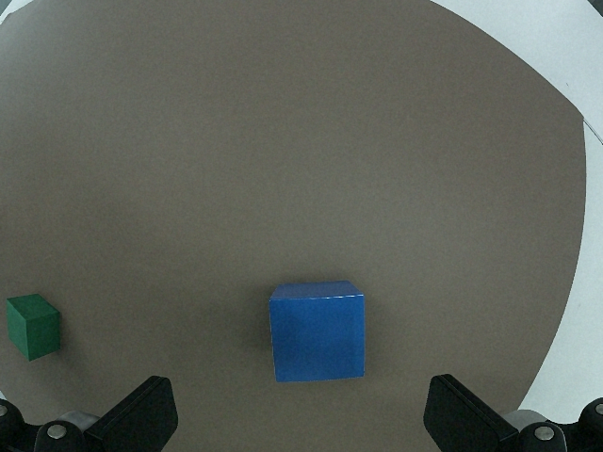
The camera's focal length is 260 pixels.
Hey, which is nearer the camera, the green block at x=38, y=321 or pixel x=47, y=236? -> The green block at x=38, y=321 is closer.
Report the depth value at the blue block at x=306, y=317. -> About 12.6 centimeters.
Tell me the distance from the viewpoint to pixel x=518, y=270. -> About 17.2 centimeters from the camera.
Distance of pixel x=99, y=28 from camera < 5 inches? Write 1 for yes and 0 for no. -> 0
